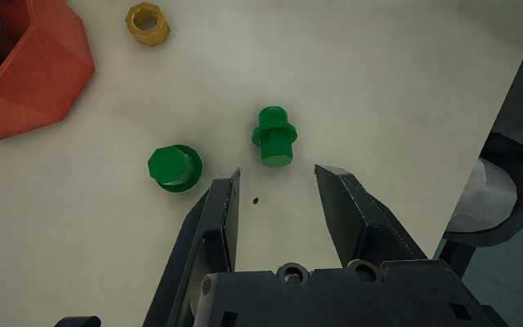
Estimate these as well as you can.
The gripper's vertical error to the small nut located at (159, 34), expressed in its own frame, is 5.7 centimetres up.
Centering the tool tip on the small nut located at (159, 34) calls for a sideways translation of 7.3 centimetres to the left.
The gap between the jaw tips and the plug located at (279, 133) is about 1.5 centimetres.
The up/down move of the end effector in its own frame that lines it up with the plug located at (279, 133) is 1.2 centimetres up.
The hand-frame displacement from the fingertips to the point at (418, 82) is 9.7 centimetres to the right, 2.9 centimetres up and 5.3 centimetres forward.
